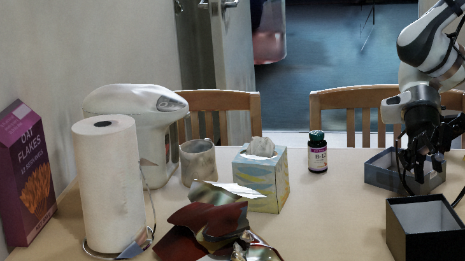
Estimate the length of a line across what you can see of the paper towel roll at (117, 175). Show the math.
Actual span ≈ 32.3 cm
Edge pixels: (109, 114), (130, 257)
Apparent span = sqrt((130 - 109)^2 + (257 - 114)^2) = 145 px
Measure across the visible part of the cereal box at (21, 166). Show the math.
Actual span ≈ 32.0 cm
Edge pixels: (8, 106), (36, 236)
Apparent span = sqrt((36 - 8)^2 + (236 - 106)^2) = 133 px
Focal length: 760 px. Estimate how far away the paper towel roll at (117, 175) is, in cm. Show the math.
Distance from the camera = focal length * actual span / apparent span = 760 * 32.3 / 145 = 169.3 cm
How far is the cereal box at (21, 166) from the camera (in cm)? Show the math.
Distance from the camera = focal length * actual span / apparent span = 760 * 32.0 / 133 = 182.9 cm
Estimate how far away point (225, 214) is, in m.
1.590
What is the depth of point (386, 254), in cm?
161.1
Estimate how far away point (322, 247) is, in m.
1.662
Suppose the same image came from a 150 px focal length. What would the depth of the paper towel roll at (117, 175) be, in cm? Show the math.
Distance from the camera = focal length * actual span / apparent span = 150 * 32.3 / 145 = 33.4 cm
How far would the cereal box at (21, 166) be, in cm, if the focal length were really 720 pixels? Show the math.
Distance from the camera = focal length * actual span / apparent span = 720 * 32.0 / 133 = 173.2 cm
